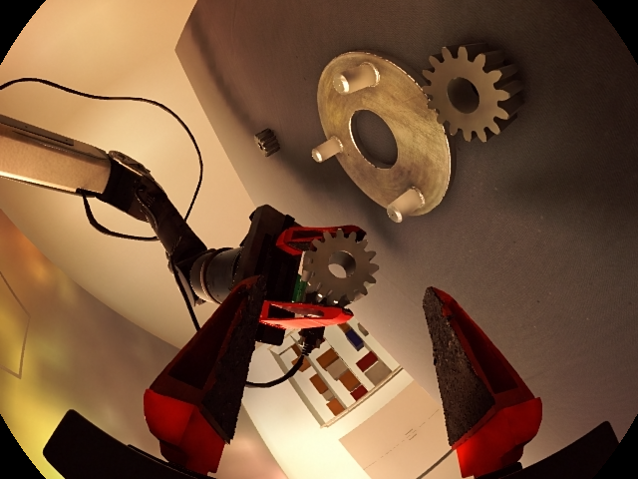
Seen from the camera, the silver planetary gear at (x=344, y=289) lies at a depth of 13 cm.
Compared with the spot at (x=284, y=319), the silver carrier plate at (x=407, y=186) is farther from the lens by 3 cm.
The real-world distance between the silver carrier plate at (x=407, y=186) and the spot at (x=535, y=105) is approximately 11 cm.
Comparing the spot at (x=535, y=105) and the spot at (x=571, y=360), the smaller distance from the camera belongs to the spot at (x=535, y=105).
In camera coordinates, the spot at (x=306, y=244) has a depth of 18 cm.
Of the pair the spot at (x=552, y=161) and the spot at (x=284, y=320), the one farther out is the spot at (x=284, y=320).
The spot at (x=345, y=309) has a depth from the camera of 13 cm.
